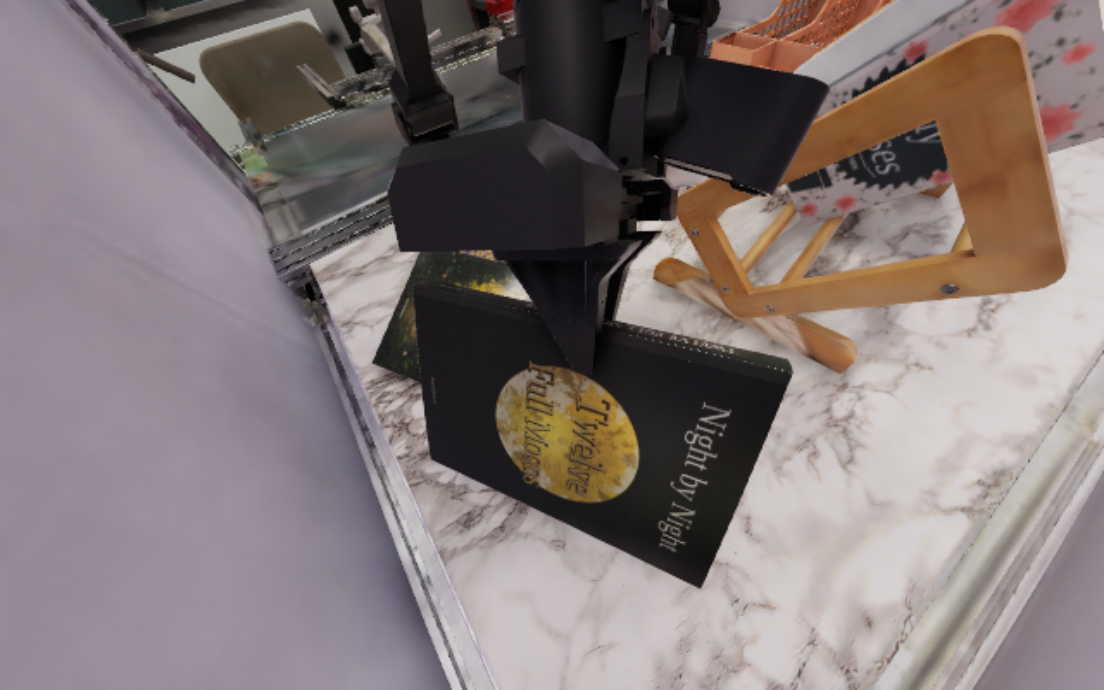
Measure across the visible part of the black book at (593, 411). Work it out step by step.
True size ≈ 21.3 cm
Opposite edges: (417, 338), (750, 476)
Apparent size = √((750 - 417)² + (476 - 338)²) = 360 px
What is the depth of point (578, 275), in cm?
15.1
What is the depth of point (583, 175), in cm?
7.4
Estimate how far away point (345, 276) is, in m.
0.49
